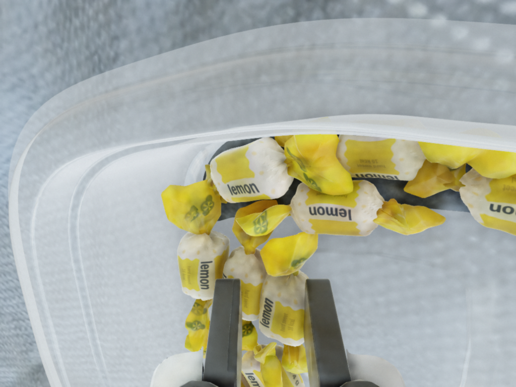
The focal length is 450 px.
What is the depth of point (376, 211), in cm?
11.5
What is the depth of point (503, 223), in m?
0.100
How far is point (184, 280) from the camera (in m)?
0.147
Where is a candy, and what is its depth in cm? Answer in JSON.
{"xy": [248, 175], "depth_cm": 12.0}
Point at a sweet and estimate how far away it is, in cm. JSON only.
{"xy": [291, 281], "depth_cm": 13.5}
